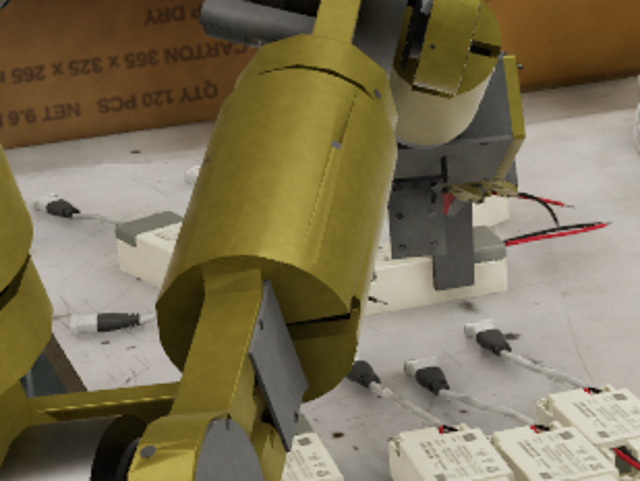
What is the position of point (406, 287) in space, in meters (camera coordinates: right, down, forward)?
(0.049, 0.027, 1.344)

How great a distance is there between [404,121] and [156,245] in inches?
16.21

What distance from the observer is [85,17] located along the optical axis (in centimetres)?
169.9

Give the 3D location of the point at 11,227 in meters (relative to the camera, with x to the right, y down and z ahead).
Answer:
(-0.082, -0.004, 0.643)

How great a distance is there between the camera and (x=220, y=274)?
2.494 feet

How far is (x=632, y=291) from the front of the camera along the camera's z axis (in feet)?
4.415

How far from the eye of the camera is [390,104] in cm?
86.0

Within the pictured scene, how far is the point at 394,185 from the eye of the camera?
3.728 ft

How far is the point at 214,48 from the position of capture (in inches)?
68.07

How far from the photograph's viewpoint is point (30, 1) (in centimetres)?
168.6

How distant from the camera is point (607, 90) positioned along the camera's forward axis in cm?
174.4

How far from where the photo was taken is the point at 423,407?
1.214m

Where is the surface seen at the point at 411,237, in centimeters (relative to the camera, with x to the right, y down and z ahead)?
(4.4, -0.1, 115.3)

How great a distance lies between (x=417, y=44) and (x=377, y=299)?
17.22 inches
